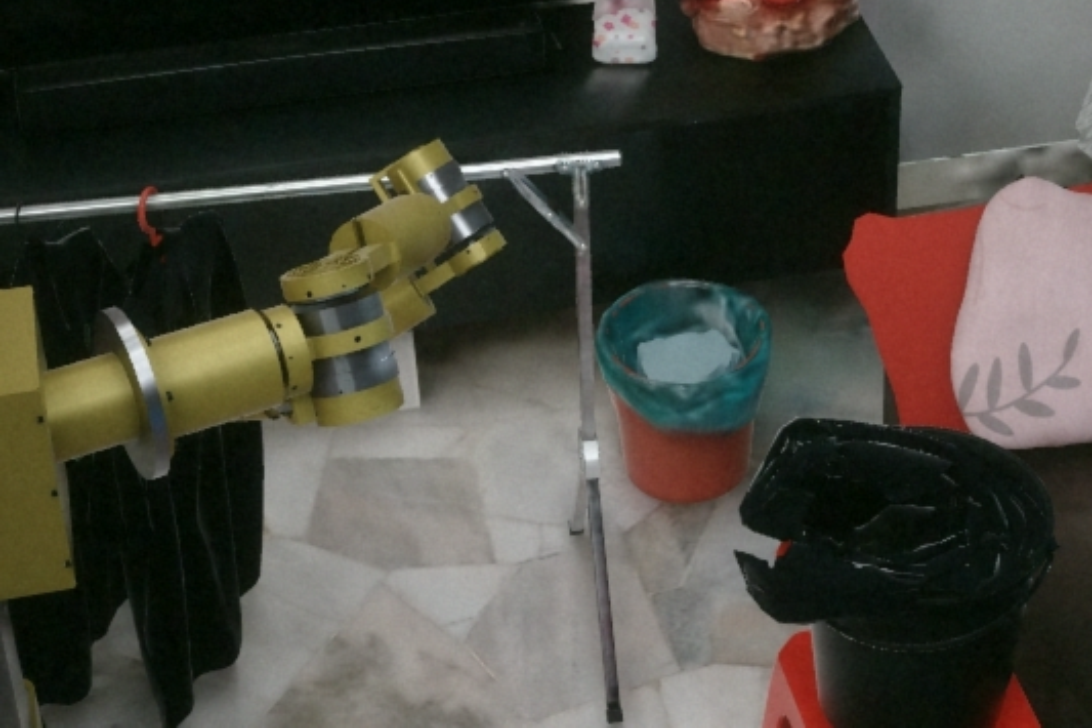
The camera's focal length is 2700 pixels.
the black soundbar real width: 0.1 m
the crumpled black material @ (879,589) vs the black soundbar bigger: the black soundbar
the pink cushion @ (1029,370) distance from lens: 3.7 m
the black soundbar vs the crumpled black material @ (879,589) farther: the black soundbar
